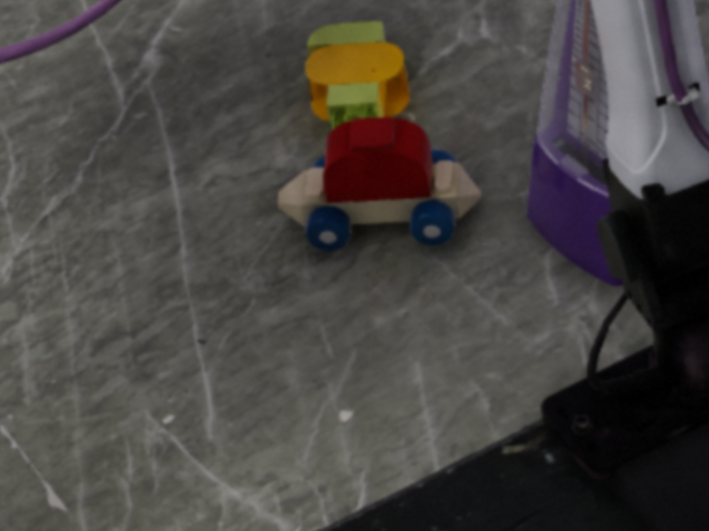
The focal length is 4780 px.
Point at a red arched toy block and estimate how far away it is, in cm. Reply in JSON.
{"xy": [393, 147], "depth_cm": 290.7}
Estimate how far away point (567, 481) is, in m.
2.776
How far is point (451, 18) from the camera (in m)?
3.095
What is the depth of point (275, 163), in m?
3.008
